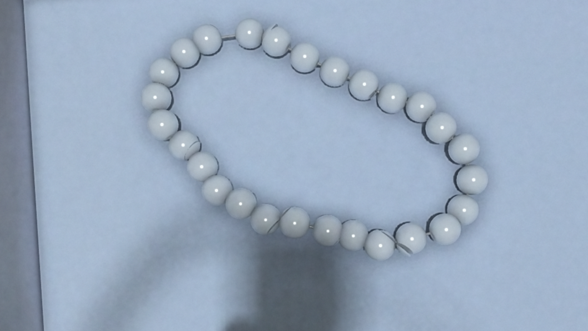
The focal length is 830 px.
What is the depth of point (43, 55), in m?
0.283
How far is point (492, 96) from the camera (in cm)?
27.9
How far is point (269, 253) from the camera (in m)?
0.269
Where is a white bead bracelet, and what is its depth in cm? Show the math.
Position in the image: (422, 101)
Endpoints: (148, 74), (472, 222)
Apparent size = √((472 - 148)² + (222 - 74)²) = 356 px
True size ≈ 11.6 cm
Distance from the camera = focal length · true size / apparent size = 830 · 11.6 / 356 = 27.0 cm
